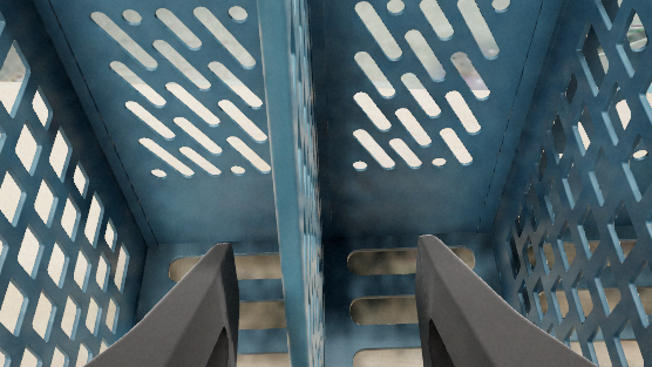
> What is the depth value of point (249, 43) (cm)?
By my estimate, point (249, 43) is 20.6 cm from the camera.
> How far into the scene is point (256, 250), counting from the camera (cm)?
The depth at point (256, 250) is 29.9 cm.
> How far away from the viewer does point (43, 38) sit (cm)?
From the viewpoint of this photo, point (43, 38) is 19.7 cm away.
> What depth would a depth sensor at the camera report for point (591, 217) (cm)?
Measured from the camera, point (591, 217) is 29.5 cm away.
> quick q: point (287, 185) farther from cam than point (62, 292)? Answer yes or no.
No
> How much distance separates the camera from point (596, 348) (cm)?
The distance between the camera and point (596, 348) comes out to 27.0 cm.
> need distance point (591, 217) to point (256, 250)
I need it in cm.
The distance from point (591, 217) to point (256, 250) is 15.7 cm.
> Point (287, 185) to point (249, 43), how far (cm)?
In the real scene, point (287, 185) and point (249, 43) are separated by 12.9 cm, point to point.
